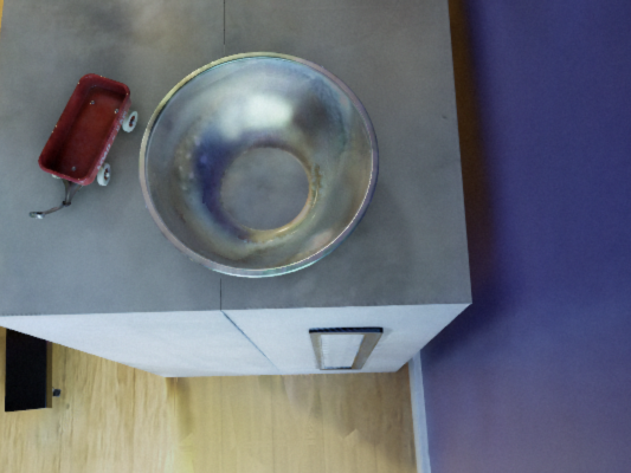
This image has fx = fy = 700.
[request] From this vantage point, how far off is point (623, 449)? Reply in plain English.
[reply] Somewhere near 38.3 cm.
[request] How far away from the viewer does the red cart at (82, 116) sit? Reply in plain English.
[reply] Looks like 64.4 cm.
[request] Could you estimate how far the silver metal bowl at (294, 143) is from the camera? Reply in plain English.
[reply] The depth is 65.5 cm.
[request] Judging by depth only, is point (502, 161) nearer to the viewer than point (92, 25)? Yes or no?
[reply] Yes
